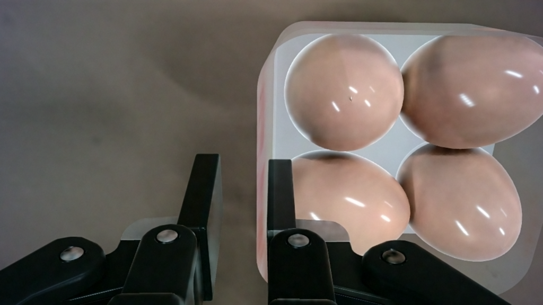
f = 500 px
Prompt: Compute the depth of point (112, 296) in camera coordinates. Report lengths in mm.
Response: 97mm.

Prompt: Tell me if the egg located at (329, 91) is nearer to the camera than 100mm.
Response: No.

Prompt: Depth of point (115, 76) from the viewer in mm?
Response: 199mm.

Prompt: What's the distance to point (504, 61) from the camera position in mm?
Response: 145mm.

Prompt: Compute the depth of point (308, 161) in camera coordinates. Report lengths in mm.
Response: 178mm.

